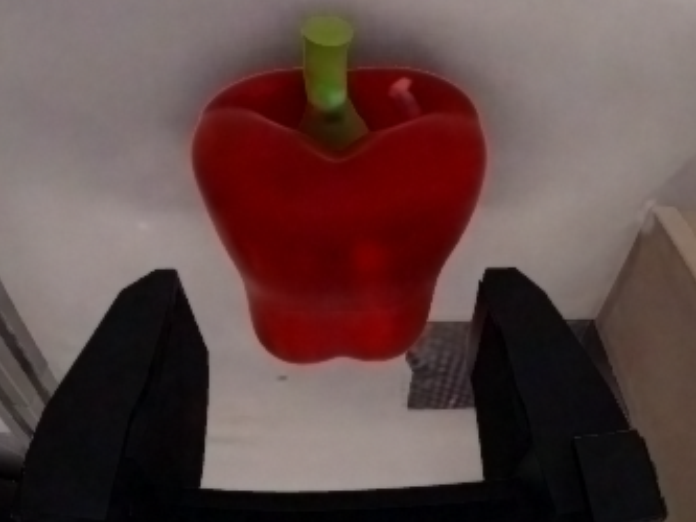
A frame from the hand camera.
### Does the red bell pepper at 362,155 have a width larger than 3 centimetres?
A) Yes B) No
A

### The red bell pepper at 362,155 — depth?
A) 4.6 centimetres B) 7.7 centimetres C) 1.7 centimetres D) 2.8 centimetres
B

